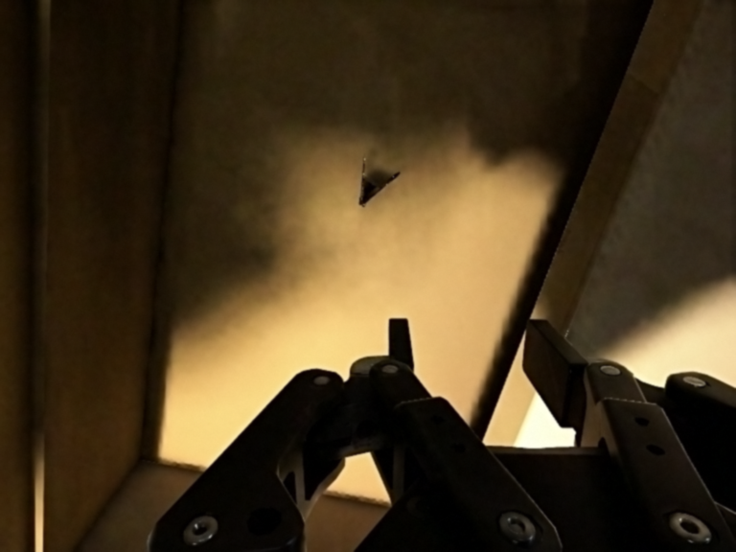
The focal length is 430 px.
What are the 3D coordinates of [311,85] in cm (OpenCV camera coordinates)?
(-4.7, -15.9, 35.7)

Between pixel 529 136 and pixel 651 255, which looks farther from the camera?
pixel 529 136

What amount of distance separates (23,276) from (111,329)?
0.105 meters

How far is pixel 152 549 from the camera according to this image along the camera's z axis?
0.064 metres

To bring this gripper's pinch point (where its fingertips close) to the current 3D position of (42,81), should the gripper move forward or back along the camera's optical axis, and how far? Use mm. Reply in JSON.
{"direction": "forward", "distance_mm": 56}

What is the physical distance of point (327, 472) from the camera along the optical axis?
0.360ft

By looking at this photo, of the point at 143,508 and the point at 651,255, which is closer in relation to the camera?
the point at 651,255

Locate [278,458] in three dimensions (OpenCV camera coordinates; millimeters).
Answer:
(-18, 36, 84)

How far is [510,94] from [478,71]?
33 mm

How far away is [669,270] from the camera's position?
0.179 meters

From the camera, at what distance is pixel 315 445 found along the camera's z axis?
4.44 inches

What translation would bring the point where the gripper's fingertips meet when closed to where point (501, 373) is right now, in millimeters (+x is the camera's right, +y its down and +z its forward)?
(101, 76, 276)

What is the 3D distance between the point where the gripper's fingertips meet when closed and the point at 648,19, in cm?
15.5

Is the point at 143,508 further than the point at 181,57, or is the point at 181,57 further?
the point at 143,508

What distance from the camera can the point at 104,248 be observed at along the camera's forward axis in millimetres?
307

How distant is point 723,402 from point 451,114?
313 mm

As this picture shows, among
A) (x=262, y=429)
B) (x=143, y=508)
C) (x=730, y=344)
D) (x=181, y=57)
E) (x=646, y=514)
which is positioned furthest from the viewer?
(x=143, y=508)

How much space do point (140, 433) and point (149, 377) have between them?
0.227ft

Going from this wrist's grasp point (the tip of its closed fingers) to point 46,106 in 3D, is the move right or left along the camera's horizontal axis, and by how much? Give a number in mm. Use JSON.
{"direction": "left", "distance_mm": 205}

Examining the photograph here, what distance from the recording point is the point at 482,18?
342mm

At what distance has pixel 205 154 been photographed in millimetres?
373

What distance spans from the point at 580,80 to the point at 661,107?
230 millimetres

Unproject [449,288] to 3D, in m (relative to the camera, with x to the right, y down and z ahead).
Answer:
(0.079, 0.013, 0.412)

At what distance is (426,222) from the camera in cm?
39.2

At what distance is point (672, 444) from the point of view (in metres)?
0.080

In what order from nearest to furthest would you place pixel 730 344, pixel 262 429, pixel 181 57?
pixel 262 429, pixel 730 344, pixel 181 57

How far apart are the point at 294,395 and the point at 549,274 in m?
0.154
